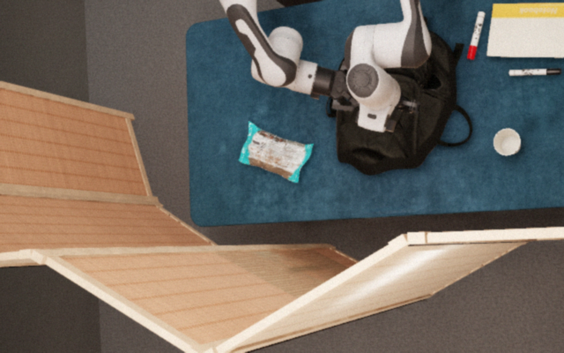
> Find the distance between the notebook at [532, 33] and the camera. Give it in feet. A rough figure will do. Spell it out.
Seven feet.
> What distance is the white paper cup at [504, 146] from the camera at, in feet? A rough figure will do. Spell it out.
Seven feet.
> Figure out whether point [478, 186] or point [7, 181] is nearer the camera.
Point [478, 186].
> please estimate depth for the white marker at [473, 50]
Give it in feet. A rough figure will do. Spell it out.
Seven feet.
